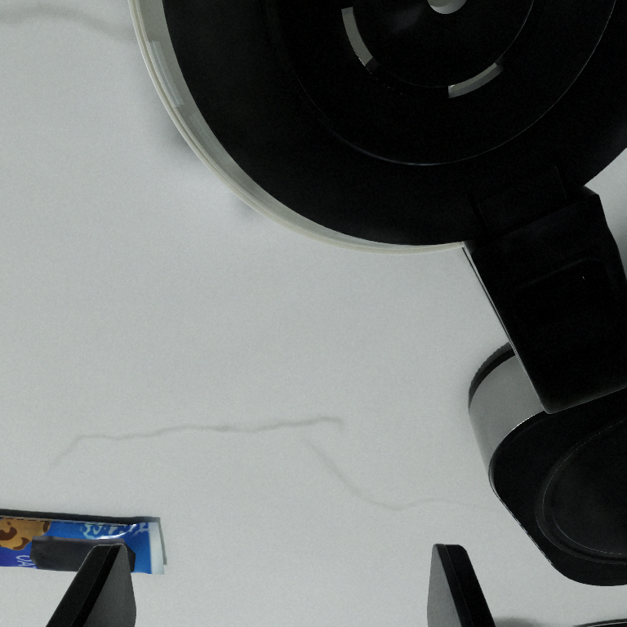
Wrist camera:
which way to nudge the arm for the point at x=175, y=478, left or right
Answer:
Left
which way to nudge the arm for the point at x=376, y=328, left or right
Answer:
Right
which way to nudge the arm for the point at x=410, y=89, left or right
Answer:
Right
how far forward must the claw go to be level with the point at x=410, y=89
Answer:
7 millimeters
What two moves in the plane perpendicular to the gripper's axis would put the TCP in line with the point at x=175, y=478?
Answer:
70 millimeters left / 89 millimeters down
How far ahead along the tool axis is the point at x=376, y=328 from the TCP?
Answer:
132 millimeters
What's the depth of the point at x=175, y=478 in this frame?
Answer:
299 millimeters
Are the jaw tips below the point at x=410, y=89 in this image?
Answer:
Yes
